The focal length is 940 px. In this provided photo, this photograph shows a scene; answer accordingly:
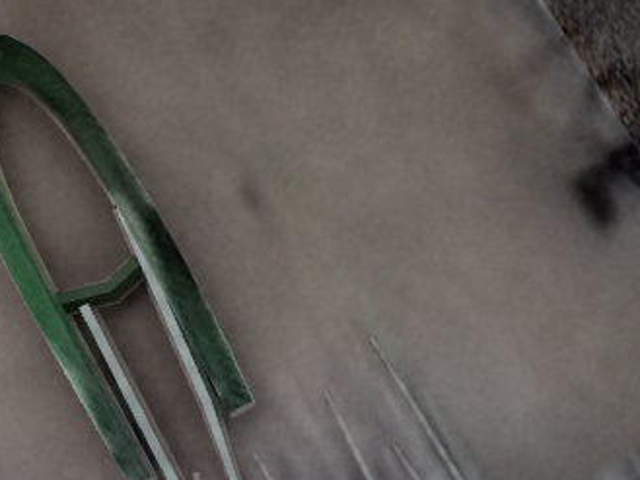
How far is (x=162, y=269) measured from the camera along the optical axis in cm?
13.0

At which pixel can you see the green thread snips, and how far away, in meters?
(148,230), 0.132 meters

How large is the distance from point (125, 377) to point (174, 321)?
0.010 m

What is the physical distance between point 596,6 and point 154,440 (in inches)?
3.52

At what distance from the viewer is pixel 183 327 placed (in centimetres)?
13.0

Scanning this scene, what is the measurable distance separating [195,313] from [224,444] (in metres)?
0.018

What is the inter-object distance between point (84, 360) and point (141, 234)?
0.063 ft

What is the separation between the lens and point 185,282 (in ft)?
0.426

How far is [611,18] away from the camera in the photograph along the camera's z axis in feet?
0.453

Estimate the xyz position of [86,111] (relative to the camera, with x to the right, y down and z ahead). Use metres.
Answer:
(-0.034, -0.019, 0.136)

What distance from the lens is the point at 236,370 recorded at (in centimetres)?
12.8

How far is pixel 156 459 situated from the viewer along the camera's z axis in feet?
0.412

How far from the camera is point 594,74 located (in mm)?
150

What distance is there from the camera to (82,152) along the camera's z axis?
135mm

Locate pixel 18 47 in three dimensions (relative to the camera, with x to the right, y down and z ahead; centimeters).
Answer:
(-4.5, -2.9, 13.8)
